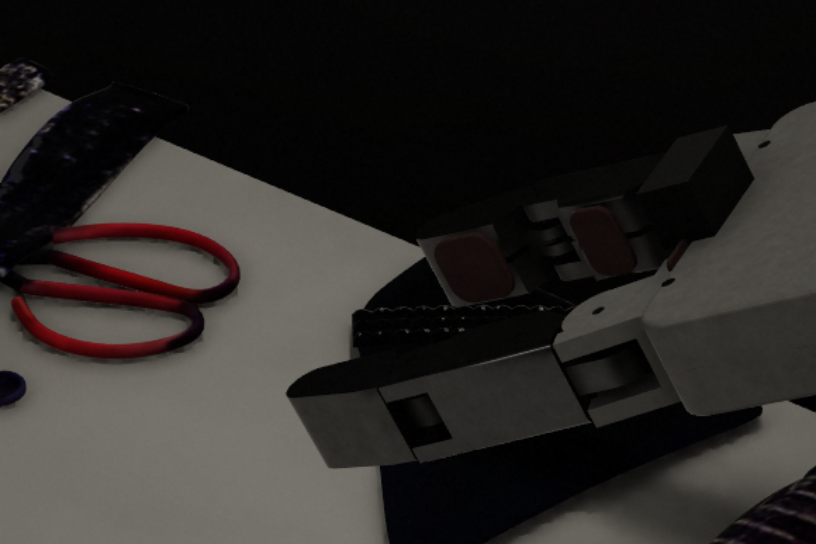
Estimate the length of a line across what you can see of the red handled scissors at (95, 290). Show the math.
Physical span ≈ 9.9 cm
Opposite edges: (14, 290), (233, 290)
Span in the image = 233 − 14 = 219 px
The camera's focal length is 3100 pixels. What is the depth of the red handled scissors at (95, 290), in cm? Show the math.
Depth = focal length × physical span / span in the image = 3100 × 9.9 / 219 = 140.1 cm
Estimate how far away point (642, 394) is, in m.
1.084
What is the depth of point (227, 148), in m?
2.893
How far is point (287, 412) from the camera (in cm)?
132.2
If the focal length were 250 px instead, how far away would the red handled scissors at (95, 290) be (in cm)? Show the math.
Depth = focal length × physical span / span in the image = 250 × 9.9 / 219 = 11.3 cm
